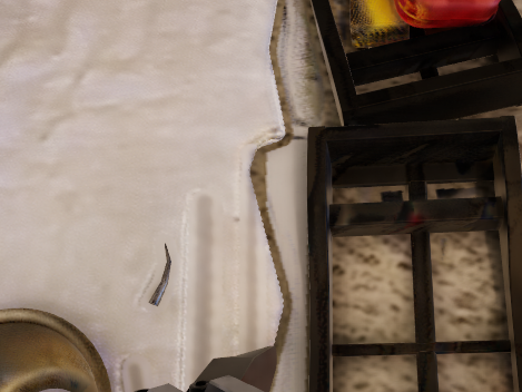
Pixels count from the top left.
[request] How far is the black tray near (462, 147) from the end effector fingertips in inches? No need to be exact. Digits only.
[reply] 4
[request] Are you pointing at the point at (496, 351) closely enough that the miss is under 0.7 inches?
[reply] nope
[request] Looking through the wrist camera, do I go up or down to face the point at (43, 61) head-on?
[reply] up
